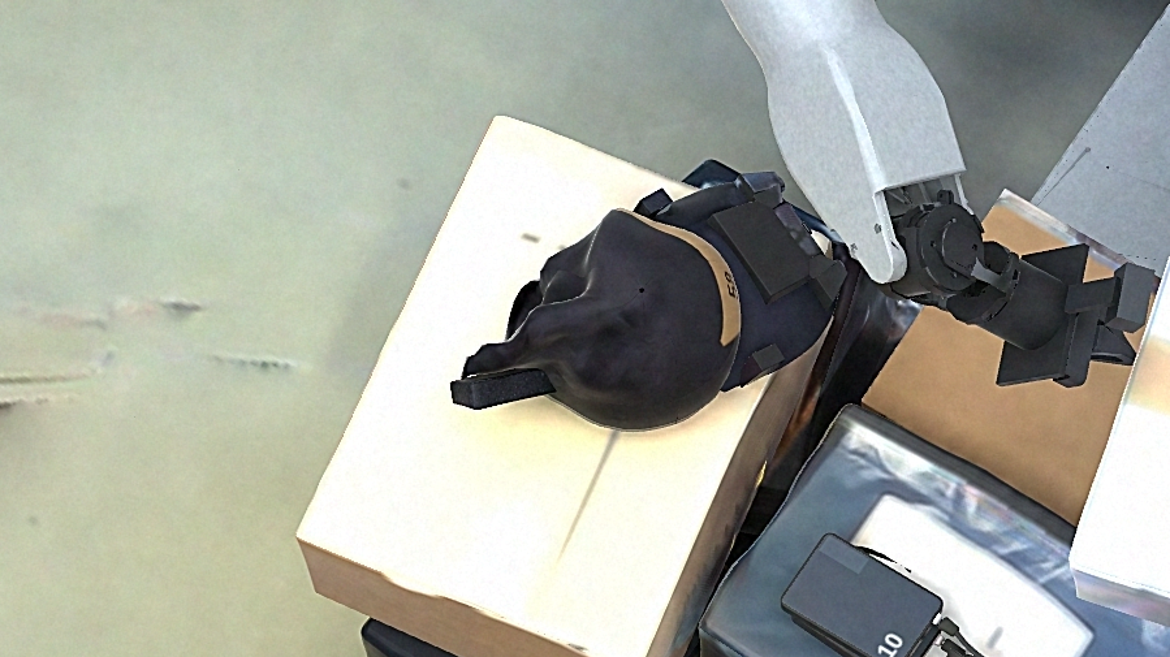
> which is larger the power bank at (872, 610) or the dark cap
dark cap
> Using depth, how far is the dark cap at (743, 238) from the power bank at (872, 610) (m)? A rough figure will do.
0.3
> The power bank at (872, 610) less wide than 0.03 m? (yes/no)
no
